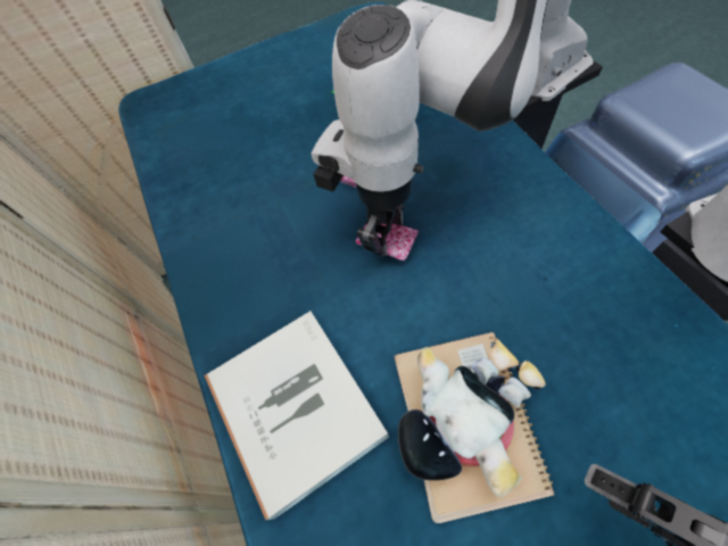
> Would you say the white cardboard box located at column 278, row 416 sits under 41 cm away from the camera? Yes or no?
no
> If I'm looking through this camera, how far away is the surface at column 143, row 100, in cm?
93.9 cm
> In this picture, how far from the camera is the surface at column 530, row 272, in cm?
64.5 cm
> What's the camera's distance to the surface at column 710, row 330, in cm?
57.7 cm
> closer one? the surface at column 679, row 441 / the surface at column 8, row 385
the surface at column 8, row 385
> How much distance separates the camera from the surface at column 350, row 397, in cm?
53.9 cm
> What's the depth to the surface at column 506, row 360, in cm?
49.9 cm
